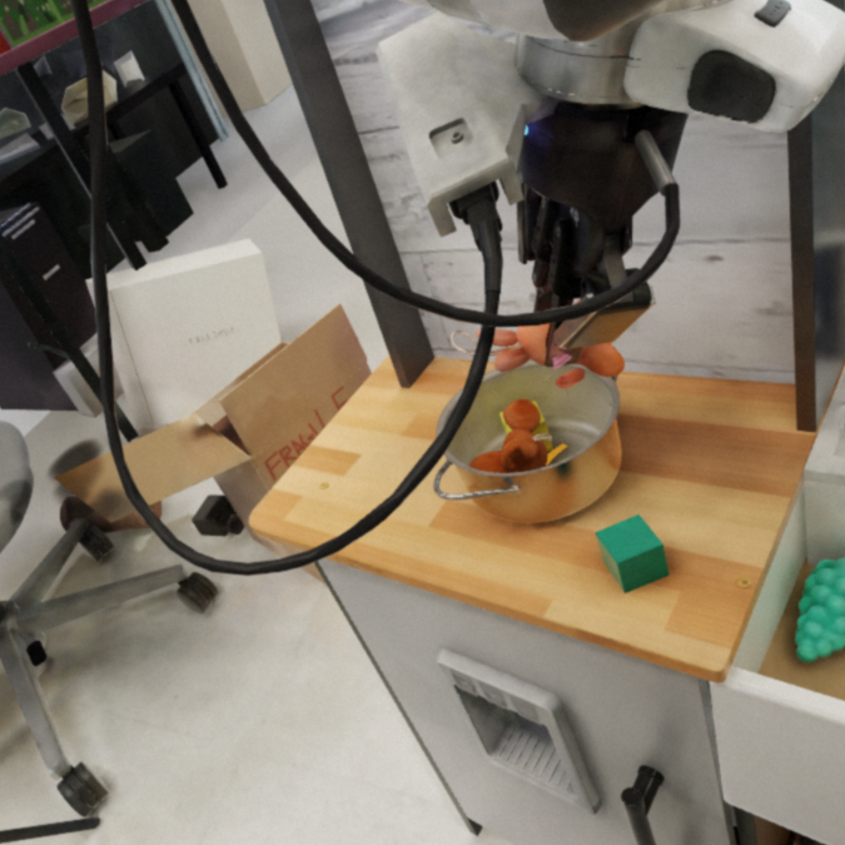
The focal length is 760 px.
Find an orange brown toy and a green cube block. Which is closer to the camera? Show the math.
Orange brown toy: pixel (521, 414), depth ~ 55.8 cm
Green cube block: pixel (627, 565), depth ~ 45.9 cm
Compare the depths: 45.9 < 55.8
Closer: green cube block
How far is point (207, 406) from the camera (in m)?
1.438
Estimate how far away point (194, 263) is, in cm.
184.2
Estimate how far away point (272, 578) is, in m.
1.473
